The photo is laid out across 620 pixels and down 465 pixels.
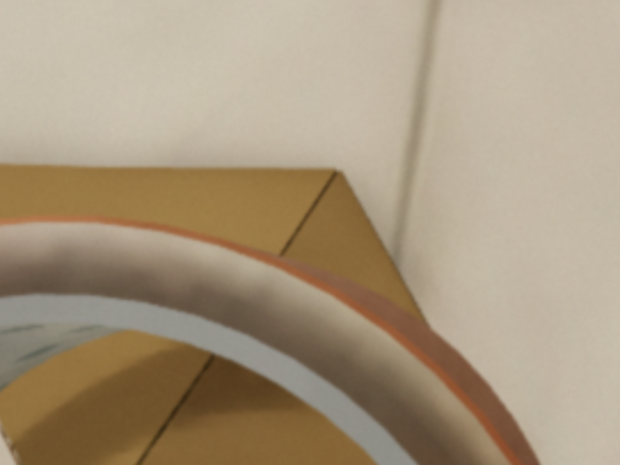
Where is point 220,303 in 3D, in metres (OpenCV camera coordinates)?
(-0.008, 0.006, 0.107)

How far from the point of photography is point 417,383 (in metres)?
0.10

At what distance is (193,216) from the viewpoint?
263 millimetres

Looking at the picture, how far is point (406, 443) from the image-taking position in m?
0.10

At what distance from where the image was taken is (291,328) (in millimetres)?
106

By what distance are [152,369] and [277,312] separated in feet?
0.39

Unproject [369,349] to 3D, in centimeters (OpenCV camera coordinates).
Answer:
(0.5, 1.0, 10.4)

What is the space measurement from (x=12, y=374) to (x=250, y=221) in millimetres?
108

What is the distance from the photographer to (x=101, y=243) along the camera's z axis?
0.11 m

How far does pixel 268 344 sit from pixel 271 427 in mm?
117

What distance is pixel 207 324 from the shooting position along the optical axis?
0.350 feet

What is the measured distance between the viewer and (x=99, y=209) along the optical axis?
267 millimetres

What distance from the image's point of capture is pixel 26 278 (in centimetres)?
11.0

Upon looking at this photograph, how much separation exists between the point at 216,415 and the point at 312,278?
11.4 centimetres

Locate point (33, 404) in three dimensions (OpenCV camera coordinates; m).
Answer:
(-0.047, 0.029, 0.216)

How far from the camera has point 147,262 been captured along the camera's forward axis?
108mm

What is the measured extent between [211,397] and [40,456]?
1.19 inches
